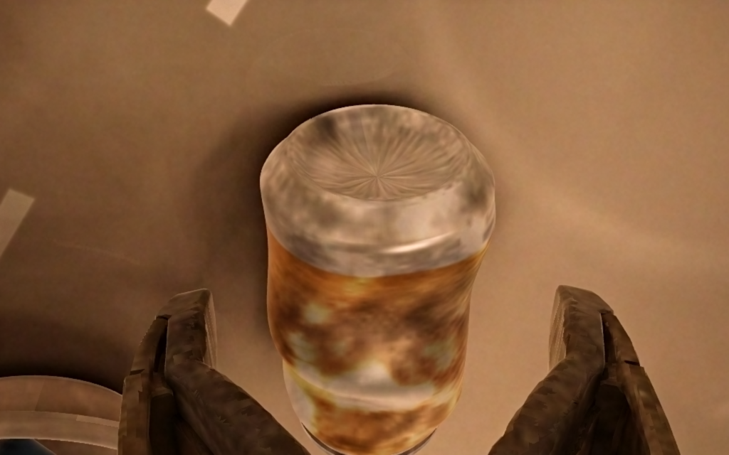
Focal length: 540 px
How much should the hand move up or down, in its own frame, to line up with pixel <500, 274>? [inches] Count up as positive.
-0.9
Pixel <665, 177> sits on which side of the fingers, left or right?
right
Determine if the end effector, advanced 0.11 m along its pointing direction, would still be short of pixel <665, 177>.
Nope
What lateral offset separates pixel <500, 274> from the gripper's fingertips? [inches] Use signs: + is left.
-2.0
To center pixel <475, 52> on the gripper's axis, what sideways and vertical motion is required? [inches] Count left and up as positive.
(-1.1, 2.8)
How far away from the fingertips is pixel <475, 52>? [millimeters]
80
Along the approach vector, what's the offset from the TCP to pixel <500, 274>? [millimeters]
45
